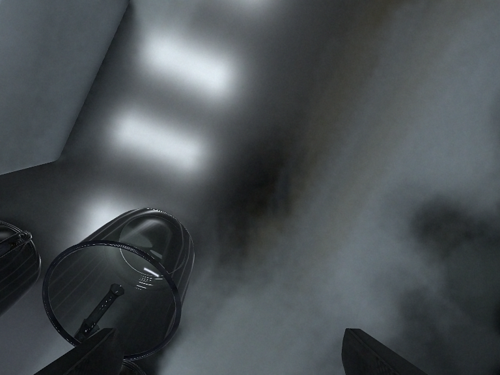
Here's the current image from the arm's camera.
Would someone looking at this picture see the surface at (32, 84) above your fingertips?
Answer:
yes
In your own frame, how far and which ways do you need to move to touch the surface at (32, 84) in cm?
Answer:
7.1 cm to the left; 8.6 cm up; 2.7 cm forward
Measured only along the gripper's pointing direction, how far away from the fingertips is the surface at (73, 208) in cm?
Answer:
6.5 cm
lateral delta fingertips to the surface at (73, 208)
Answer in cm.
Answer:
8.7 cm to the left
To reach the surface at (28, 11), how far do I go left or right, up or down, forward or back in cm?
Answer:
6.0 cm to the left; 10.5 cm up; 1.4 cm forward
